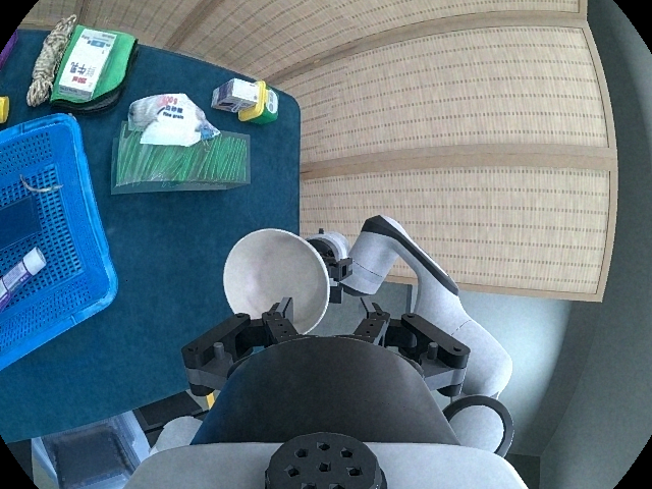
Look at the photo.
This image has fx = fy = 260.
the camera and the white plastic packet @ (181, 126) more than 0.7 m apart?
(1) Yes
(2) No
2
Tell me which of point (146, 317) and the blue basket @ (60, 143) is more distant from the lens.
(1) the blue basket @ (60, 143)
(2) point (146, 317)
2
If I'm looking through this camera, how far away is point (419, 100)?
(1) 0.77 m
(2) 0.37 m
1
